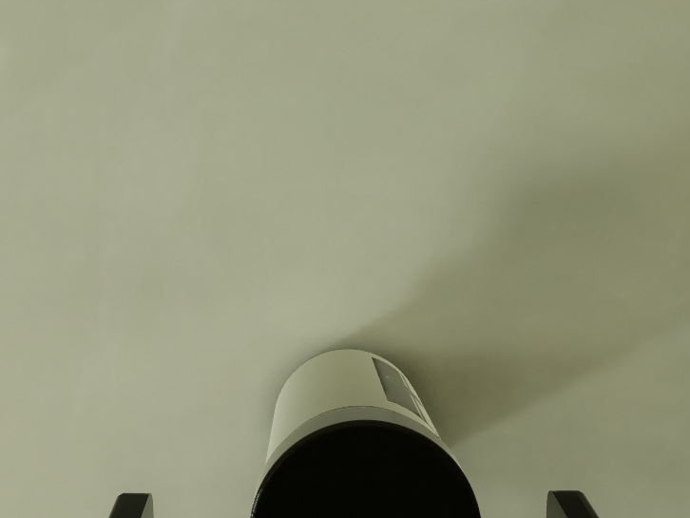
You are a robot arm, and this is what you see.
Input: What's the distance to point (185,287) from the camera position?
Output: 26.3 cm
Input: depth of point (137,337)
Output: 26.4 cm
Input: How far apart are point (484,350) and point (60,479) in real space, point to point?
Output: 13.0 cm
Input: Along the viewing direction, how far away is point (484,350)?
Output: 26.7 cm
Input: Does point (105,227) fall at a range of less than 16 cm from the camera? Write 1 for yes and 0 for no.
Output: 0
